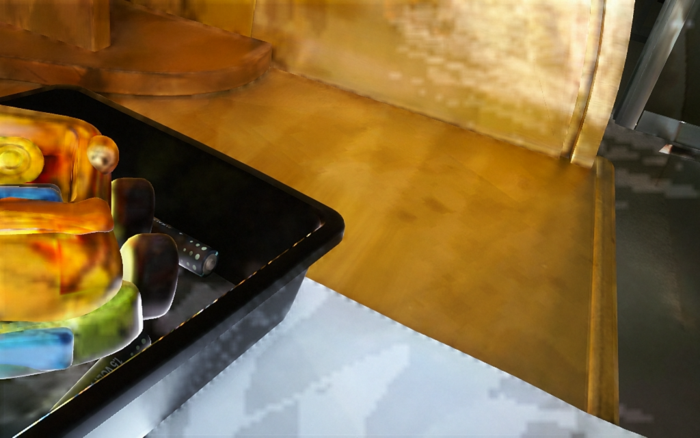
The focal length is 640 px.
Operator: Depth to point (x=470, y=430), please.
Robot: 9.6 in.
Operator: So how far away from us is point (x=249, y=222) in this picture?
Robot: 10.8 in.
Operator: Is the gap between the camera and point (x=495, y=398) smaller than 20 in? Write 1 for yes and 0 for no.
Robot: 1
